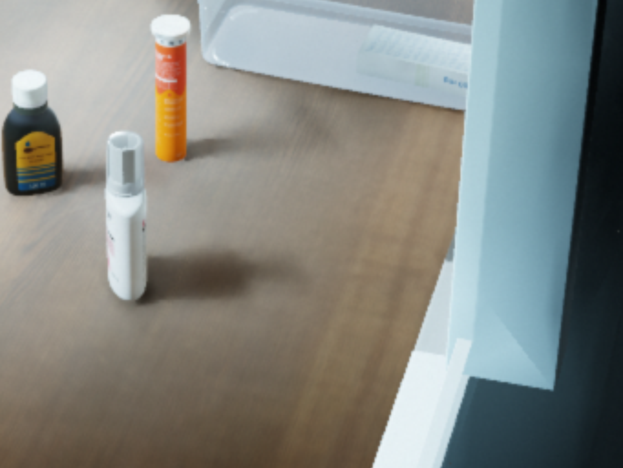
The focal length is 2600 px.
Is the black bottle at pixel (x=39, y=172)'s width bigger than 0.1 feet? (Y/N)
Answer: Y
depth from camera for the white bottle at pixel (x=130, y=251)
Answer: It's 7.0 feet away.
